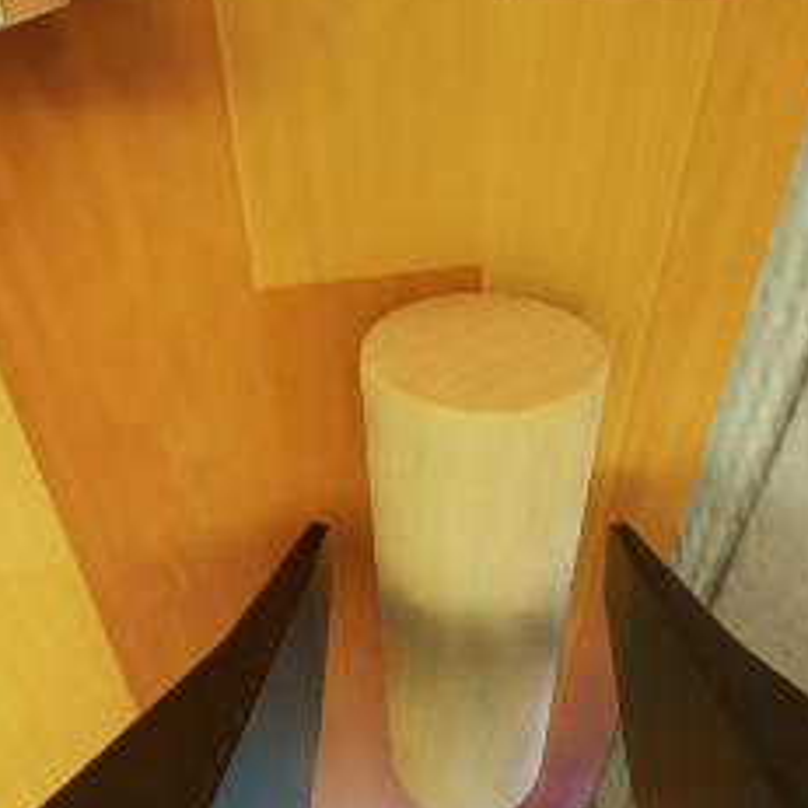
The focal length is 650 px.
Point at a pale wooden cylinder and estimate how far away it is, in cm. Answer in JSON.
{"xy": [452, 571], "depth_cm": 7.7}
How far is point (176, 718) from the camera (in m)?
0.061
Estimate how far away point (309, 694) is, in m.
0.085
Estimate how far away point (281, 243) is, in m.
0.077
